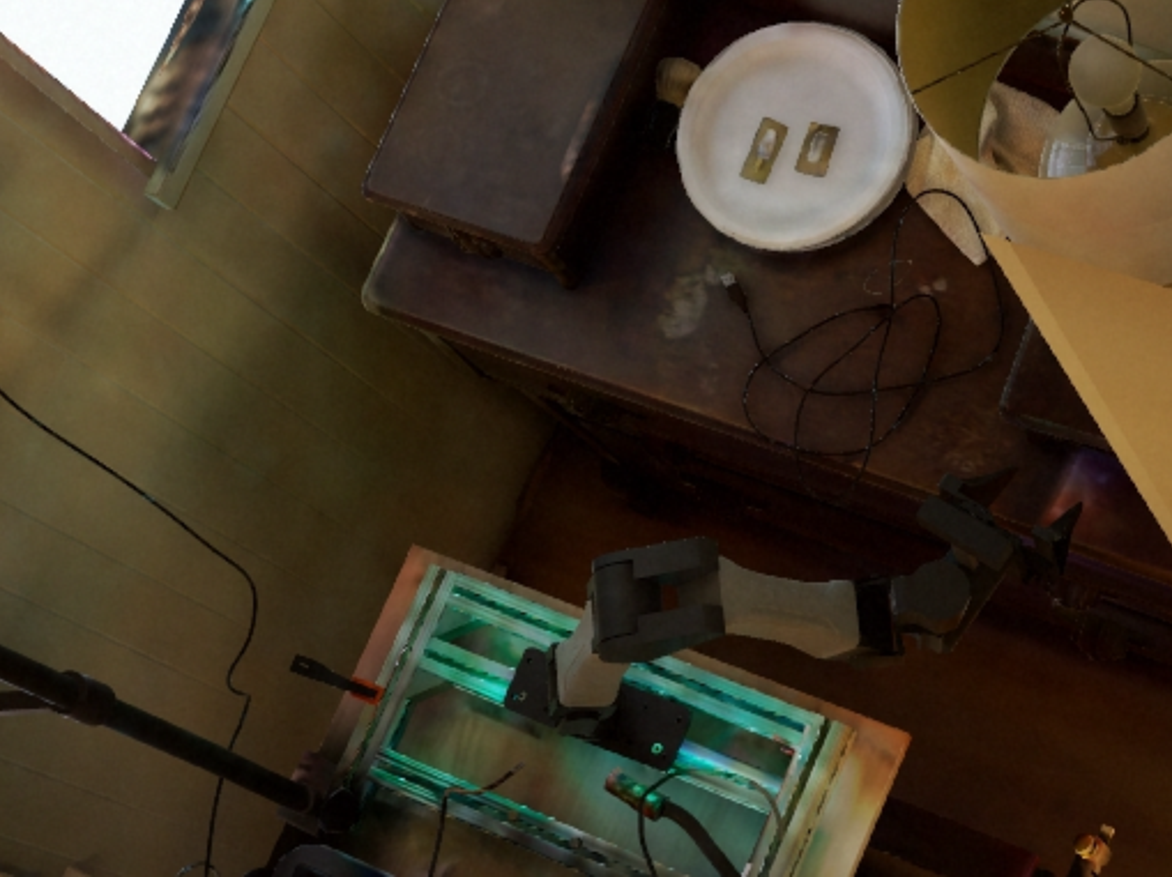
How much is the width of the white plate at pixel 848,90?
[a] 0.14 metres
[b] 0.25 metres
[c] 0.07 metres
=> b
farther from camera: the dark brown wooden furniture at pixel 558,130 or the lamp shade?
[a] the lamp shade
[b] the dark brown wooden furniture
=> b
